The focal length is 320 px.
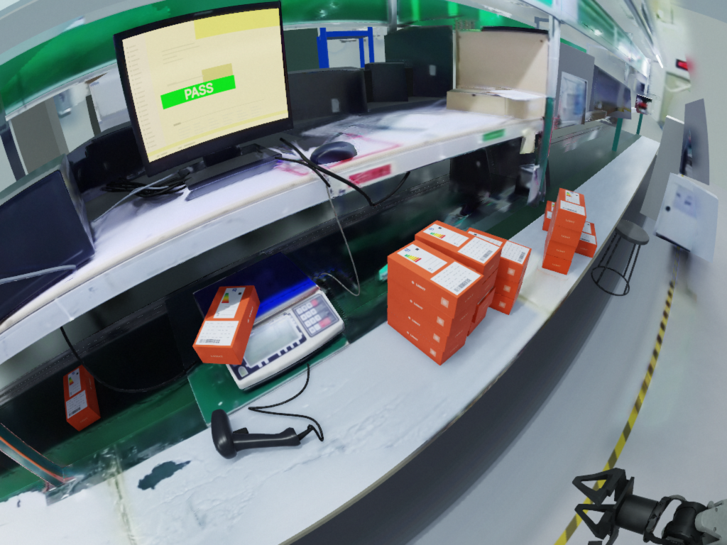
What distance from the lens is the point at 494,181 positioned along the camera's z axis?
1.623 m

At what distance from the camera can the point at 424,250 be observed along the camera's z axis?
0.697m

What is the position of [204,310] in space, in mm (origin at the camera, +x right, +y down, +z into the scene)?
(-401, 96, 747)

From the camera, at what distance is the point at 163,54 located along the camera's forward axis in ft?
1.492

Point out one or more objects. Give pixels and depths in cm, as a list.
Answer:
- black computer mouse (324, 156): 62.6 cm
- black scanner cable (308, 371): 72.5 cm
- orange box (226, 321): 63.7 cm
- computer monitor (218, 54): 52.5 cm

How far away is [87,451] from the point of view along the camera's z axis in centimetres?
53.7

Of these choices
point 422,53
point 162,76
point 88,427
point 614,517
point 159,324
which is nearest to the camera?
point 614,517

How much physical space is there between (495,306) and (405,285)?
324mm

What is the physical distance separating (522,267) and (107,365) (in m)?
1.231

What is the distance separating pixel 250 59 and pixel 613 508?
1049 millimetres

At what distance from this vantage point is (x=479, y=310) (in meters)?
0.729

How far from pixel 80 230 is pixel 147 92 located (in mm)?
303

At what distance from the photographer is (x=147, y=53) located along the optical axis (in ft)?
1.416

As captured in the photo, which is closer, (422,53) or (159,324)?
(159,324)

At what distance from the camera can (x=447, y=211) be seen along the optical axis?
53.58 inches

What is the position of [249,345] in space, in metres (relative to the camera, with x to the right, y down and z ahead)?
(-0.257, 0.166, 0.690)

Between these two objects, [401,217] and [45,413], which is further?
[401,217]

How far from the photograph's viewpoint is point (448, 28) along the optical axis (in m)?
1.148
